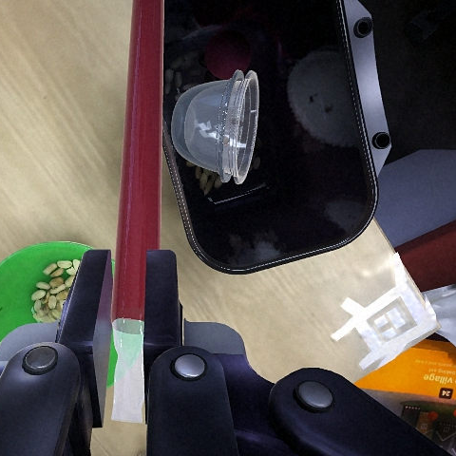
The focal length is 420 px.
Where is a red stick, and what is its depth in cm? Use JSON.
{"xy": [129, 307], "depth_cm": 9.9}
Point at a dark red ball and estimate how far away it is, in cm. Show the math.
Pixel: (221, 46)
Edges: (206, 64), (249, 43)
Size in pixels = √((249 - 206)² + (64 - 43)²) = 48 px
Physical size ≈ 4.2 cm
Distance from the camera = focal length · physical size / size in pixels = 420 · 4.2 / 48 = 36.8 cm
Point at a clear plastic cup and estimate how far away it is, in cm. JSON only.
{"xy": [194, 125], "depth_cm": 34.6}
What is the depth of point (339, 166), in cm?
30.6
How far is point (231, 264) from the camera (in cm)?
28.4
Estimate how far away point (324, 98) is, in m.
0.296
